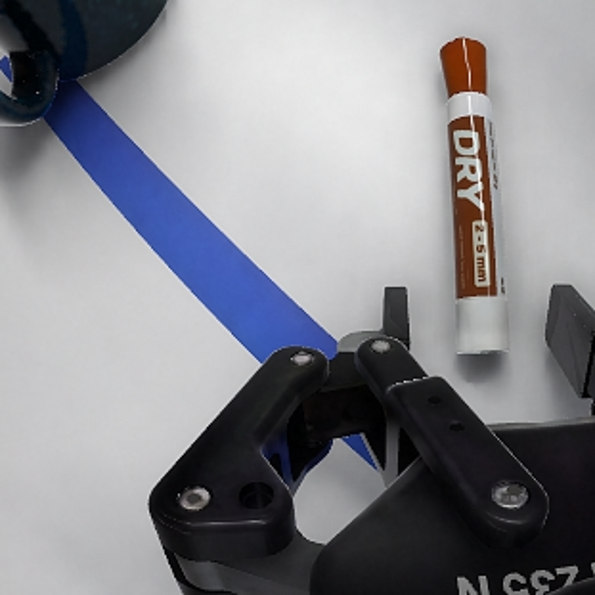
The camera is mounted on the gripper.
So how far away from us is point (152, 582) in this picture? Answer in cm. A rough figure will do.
roughly 17 centimeters
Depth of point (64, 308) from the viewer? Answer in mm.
roughly 195 millimeters
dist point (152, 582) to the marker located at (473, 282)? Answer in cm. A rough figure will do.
roughly 16 centimeters
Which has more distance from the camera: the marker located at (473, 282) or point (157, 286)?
point (157, 286)
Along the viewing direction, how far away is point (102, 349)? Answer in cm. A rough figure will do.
roughly 19 centimeters
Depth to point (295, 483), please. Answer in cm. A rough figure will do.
roughly 11 centimeters
